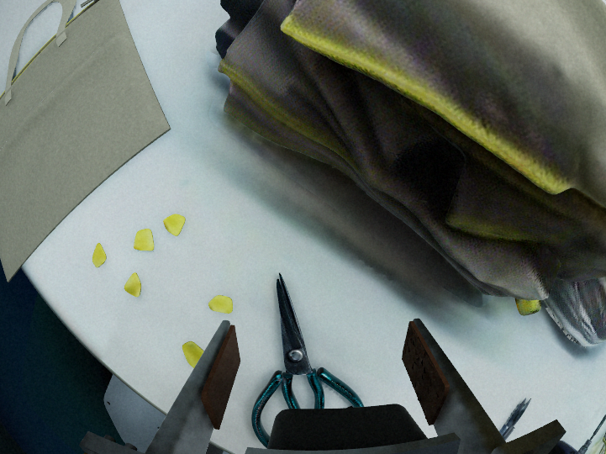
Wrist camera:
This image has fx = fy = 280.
> left or right of the gripper, the beige tote bag at (97, 81)?
left
> Tell me how far the end effector's fingertips are from the small yellow scrap at (220, 303). Report lengths in millimeters.
106
> Camera view: the green handled scissors at (297, 363) left or right of the gripper?
left
> To aim at the spot at pixel (402, 248), where should the TCP go, across and up or down, in millimeters?
right by 66, up by 20
> If the end effector travels 70 mm straight along where it's pointed, does it stop short of the beige tote bag at (97, 81)?
Yes.
> how far forward must the claw go to be level with the green handled scissors at (297, 363)
Report lengths in millimeters.
54
> how far left-right is the spot at pixel (263, 394) relative to the hand
Report lengths in millimeters.
left by 44
